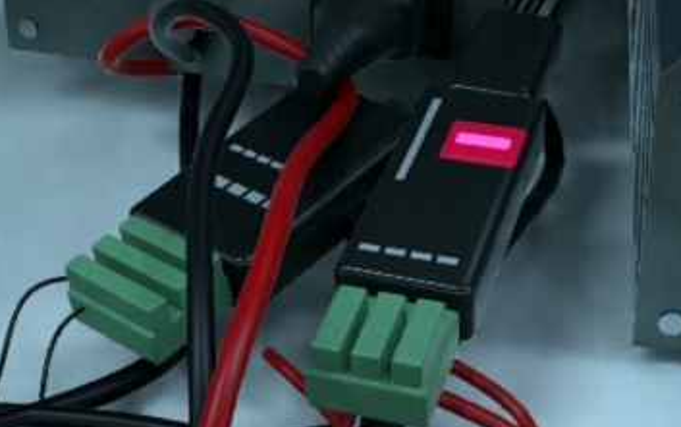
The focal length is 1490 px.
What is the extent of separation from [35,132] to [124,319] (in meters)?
0.110

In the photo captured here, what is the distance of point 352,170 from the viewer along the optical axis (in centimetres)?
27.2

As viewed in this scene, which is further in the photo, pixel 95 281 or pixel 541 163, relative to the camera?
pixel 541 163

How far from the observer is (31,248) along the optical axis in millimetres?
307

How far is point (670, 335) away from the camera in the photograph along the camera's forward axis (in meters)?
0.266

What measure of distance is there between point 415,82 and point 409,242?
0.276ft

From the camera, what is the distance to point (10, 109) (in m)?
0.360

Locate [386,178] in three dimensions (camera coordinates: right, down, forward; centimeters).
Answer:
(0.8, -0.6, 26.4)

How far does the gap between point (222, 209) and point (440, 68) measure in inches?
3.04

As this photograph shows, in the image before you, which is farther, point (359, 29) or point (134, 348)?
point (359, 29)

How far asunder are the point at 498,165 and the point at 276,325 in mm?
53

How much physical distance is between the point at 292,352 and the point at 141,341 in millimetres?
35

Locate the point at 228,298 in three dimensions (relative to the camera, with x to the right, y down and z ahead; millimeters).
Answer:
(-20, 15, 261)

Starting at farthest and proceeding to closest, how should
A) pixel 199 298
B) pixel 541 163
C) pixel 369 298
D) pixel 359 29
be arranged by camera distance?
pixel 541 163, pixel 359 29, pixel 369 298, pixel 199 298

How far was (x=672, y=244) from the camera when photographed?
0.842ft

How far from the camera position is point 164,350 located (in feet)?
0.826

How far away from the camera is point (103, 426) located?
246 millimetres

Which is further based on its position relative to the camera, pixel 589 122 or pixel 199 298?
pixel 589 122

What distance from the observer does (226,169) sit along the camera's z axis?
10.89 inches

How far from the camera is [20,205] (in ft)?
1.053

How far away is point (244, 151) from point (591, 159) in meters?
0.091

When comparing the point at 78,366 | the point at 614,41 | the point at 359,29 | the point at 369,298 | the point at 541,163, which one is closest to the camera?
the point at 369,298

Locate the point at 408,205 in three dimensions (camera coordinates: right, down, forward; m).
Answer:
(0.012, -0.001, 0.258)
